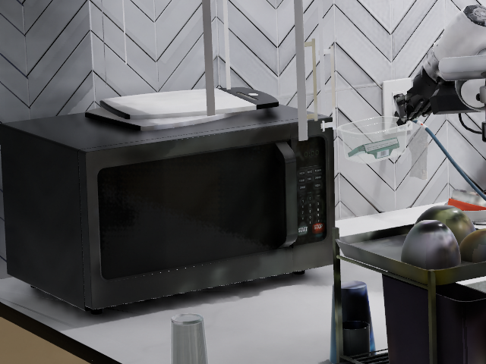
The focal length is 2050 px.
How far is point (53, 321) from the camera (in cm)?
387.5
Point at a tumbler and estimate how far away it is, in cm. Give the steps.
Location: (192, 338)
Endpoints: (171, 338), (205, 338)
Size in the image = 205 - 171 = 34 px
Physical size: about 5.8 cm
Distance = focal length * physical size / size in the image = 2050 * 5.8 / 34 = 349.7 cm
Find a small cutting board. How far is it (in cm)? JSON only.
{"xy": [156, 103], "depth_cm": 413.5}
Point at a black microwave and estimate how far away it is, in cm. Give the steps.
Location: (224, 186)
Endpoints: (4, 217), (334, 203)
Size in the image = sqrt((334 - 4)^2 + (217 - 203)^2) = 330 px
Physical size: about 65.5 cm
Distance = focal length * physical size / size in the image = 2050 * 65.5 / 330 = 406.9 cm
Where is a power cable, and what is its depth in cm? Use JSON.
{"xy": [452, 161], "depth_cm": 448.3}
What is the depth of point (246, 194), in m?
3.979
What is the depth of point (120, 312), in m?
3.917
